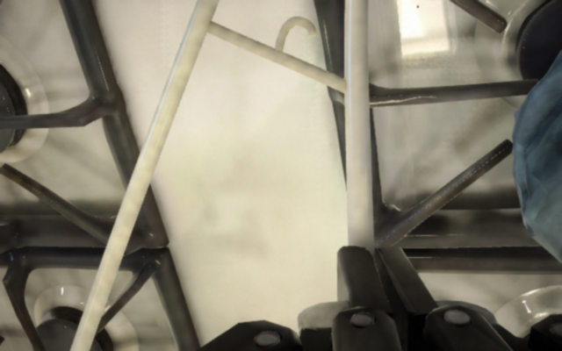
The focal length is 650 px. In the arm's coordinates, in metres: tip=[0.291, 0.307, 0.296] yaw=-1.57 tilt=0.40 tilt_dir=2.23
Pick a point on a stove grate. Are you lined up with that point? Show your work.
Stove grate: pixel (121, 142)
Going straight down, the gripper lands at: (436, 26)
Gap right in the picture: about -0.189 m
Gap up in the picture: about -0.084 m
Picture right, in the arm's axes = (cos(yaw), sin(yaw)) = (cos(-1.57), sin(-1.57)) = (0.001, -1.000)
Picture up, in the arm's axes = (-sin(yaw), cos(yaw)) = (1.000, 0.001)
Move = gap right * picture right + gap up * picture up = -0.189 * (0.001, -1.000) + (-0.084) * (1.000, 0.001) = (-0.084, 0.189) m
Target = tip + move = (0.291, 0.307) + (-0.084, 0.189) = (0.207, 0.496) m
Distance to move = sqrt((-0.084)^2 + 0.189^2) = 0.207 m
Lined up (within 0.02 m)? 0.207 >= 0.02, so no
